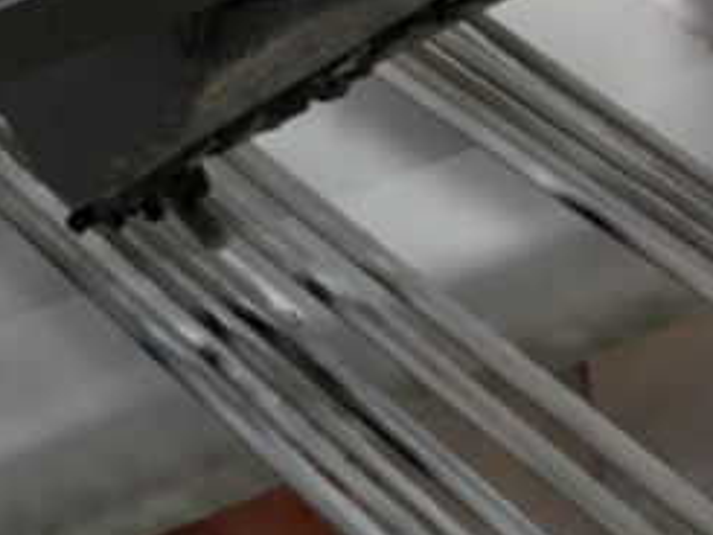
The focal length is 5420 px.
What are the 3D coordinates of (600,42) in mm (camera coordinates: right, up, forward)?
(27, 25, 596)

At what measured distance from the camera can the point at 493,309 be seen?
569 mm

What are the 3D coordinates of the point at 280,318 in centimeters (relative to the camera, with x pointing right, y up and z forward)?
(-0.8, -0.5, 54.0)

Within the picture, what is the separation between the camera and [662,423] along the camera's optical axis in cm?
74.8

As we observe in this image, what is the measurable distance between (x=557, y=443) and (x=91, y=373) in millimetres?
263

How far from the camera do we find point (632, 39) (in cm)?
59.8

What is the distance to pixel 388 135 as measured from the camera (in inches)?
22.59

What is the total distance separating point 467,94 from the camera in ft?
1.89

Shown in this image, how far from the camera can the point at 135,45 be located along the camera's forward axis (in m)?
0.30

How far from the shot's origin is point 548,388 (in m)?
0.54

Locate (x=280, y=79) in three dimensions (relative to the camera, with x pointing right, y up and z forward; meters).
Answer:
(-0.004, 0.011, 0.313)

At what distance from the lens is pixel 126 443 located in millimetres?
536

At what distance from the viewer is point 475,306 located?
0.57 m

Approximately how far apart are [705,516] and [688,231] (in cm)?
4.3

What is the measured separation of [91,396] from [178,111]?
0.22 metres
